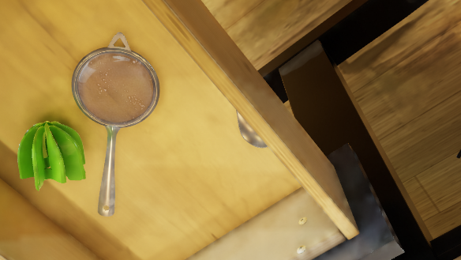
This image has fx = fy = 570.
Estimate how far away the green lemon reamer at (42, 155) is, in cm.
50.1
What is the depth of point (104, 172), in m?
0.547
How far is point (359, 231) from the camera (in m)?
0.492
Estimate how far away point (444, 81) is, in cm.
116.3
